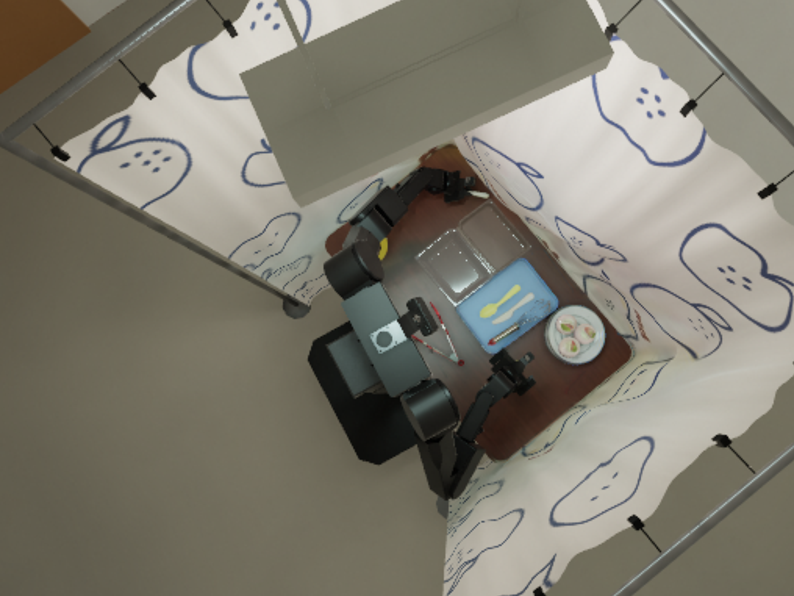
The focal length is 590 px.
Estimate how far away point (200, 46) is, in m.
1.031
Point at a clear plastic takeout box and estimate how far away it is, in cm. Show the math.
Position in the image: (464, 271)
Edges: (433, 282), (511, 222)
Size in the image = sqrt((511 - 433)**2 + (282 - 222)**2) = 98 px
Real size ~ 34.3 cm
Distance from the camera = focal length * real size / size in the image = 590 * 34.3 / 98 = 206.5 cm
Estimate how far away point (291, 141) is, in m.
0.789
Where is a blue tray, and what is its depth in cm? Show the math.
Position in the image: (525, 280)
Edges: (472, 332), (542, 279)
Size in the image = sqrt((542 - 472)**2 + (332 - 279)**2) = 88 px
Real size ~ 30.1 cm
Distance from the camera = focal length * real size / size in the image = 590 * 30.1 / 88 = 201.8 cm
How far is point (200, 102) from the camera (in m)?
1.161
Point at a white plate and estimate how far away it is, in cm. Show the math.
Position in the image: (550, 330)
Edges: (544, 334), (604, 334)
Size in the image = 604 - 544 = 60 px
Real size ~ 20.1 cm
Distance from the camera = focal length * real size / size in the image = 590 * 20.1 / 60 = 197.7 cm
